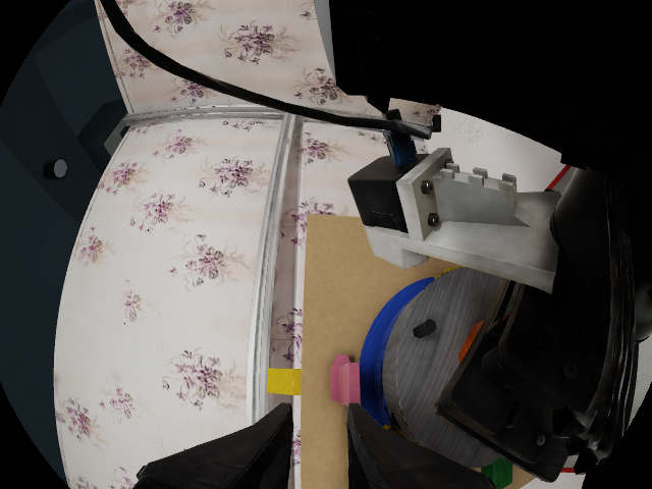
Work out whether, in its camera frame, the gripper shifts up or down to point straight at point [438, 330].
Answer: Up.
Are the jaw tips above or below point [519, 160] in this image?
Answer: Below.
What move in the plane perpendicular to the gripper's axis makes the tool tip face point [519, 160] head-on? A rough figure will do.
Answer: 31 cm right and 21 cm up.
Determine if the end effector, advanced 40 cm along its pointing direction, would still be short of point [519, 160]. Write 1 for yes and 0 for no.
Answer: 0
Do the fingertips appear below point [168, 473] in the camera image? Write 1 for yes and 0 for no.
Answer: 0.
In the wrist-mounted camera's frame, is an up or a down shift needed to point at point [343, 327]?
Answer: Up.
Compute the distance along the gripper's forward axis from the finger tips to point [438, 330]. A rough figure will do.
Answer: 4 cm.
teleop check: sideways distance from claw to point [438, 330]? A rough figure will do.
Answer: 8 cm right.
